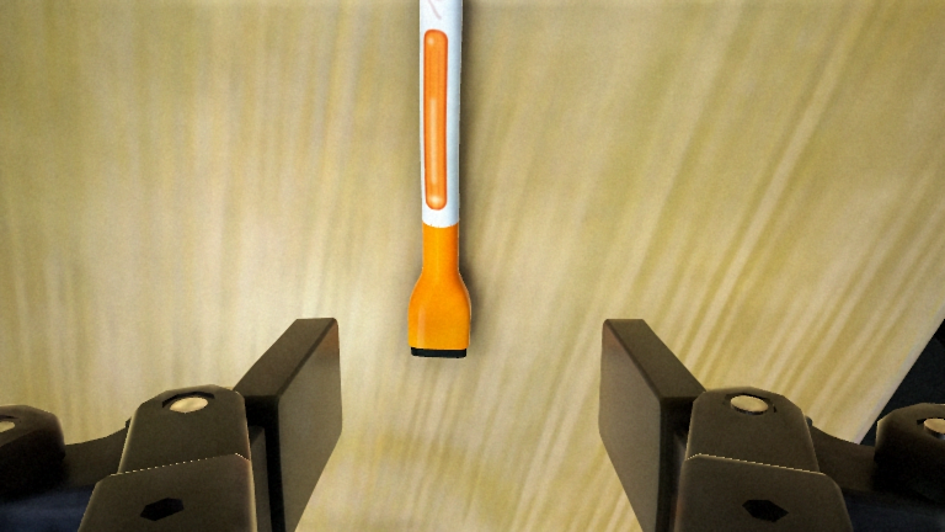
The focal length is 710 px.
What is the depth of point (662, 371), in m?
0.10
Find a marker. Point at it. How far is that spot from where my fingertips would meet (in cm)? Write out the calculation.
Where the fingertips would meet: pixel (470, 365), depth ≈ 12.7 cm
Marker: pixel (441, 211), depth ≈ 19.4 cm
Ahead = object depth - fingertip depth = 19.4 - 12.7 = 6.7 cm
Right of the fingertips ≈ -0.8 cm
Down from the fingertips ≈ -3.3 cm
Total distance = √(ahead² + right² + down²) = √(6.7² + (-0.8)² + (-3.3)²) = 7.5 cm
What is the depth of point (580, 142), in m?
0.20
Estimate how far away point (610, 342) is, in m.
0.12
